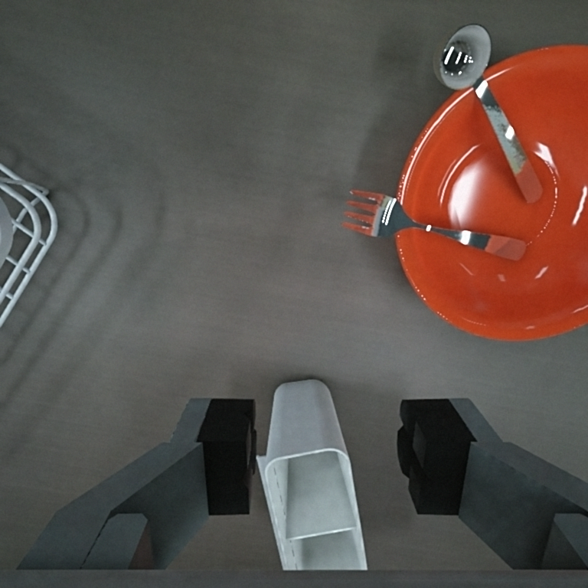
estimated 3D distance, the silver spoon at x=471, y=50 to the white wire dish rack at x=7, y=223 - 27cm
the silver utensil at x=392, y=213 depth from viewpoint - 23cm
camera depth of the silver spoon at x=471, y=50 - 21cm
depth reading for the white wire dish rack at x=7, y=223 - 20cm
